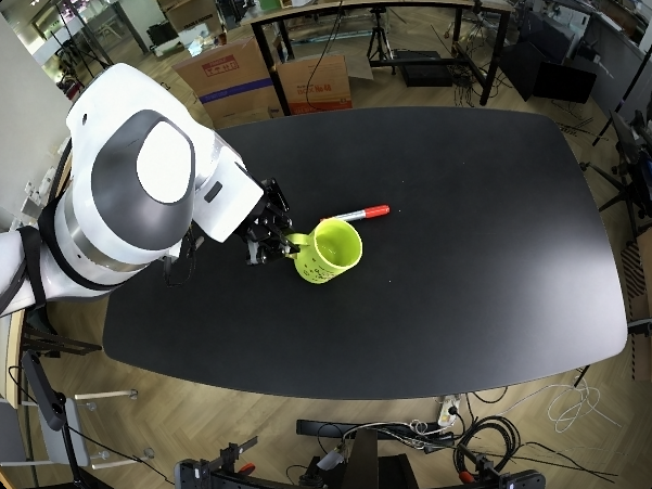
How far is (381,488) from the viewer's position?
65.6 cm

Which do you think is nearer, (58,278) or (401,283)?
(58,278)

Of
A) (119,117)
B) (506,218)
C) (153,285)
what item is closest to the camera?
(119,117)

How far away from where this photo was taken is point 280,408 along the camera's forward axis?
108.7 centimetres

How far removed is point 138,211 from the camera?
0.14 metres

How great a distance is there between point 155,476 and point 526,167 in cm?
211.9

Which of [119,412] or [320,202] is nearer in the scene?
[320,202]

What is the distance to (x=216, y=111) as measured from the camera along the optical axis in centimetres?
163.3

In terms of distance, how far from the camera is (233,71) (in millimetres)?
1374

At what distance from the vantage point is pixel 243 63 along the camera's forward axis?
4.386 feet

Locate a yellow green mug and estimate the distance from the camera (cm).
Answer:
(332,236), 49.8 cm

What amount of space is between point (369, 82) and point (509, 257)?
1794 mm

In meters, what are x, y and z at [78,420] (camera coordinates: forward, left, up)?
(0.722, 1.109, -0.789)

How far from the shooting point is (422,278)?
493mm

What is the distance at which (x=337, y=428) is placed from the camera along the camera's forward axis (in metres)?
0.99

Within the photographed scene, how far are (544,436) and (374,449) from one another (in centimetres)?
90.6

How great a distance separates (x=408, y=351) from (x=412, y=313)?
2.69 inches

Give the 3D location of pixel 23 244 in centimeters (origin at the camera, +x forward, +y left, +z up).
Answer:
(12.3, 23.1, -0.1)
